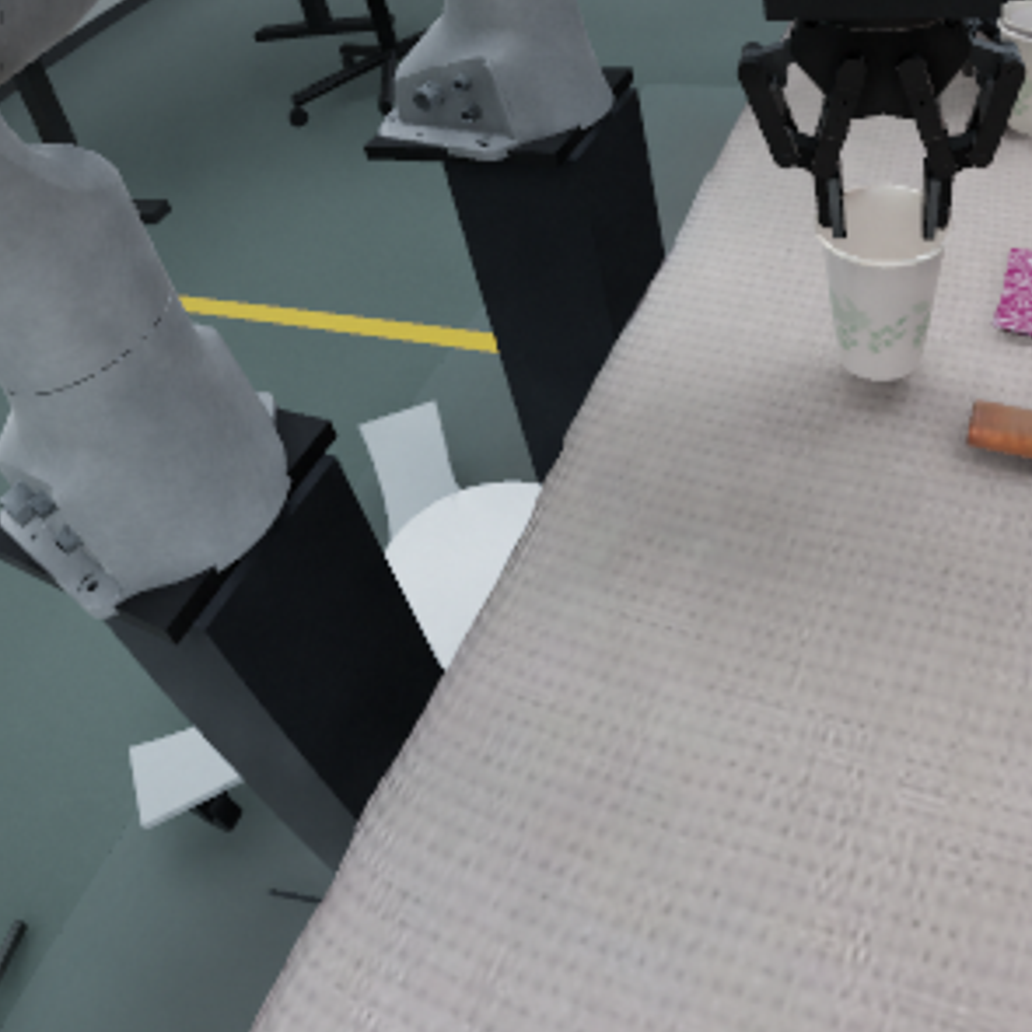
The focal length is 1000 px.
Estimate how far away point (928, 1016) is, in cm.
31.0
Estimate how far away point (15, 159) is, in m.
0.382
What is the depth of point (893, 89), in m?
0.427
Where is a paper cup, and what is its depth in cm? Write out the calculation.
Position in the image: (865, 313)
Endpoints: (885, 185), (885, 380)
Size in pixels = 380 - 185 = 195 px
Physical size ~ 10.6 cm
Depth = focal length * physical size / size in pixels = 1000 * 10.6 / 195 = 54.4 cm
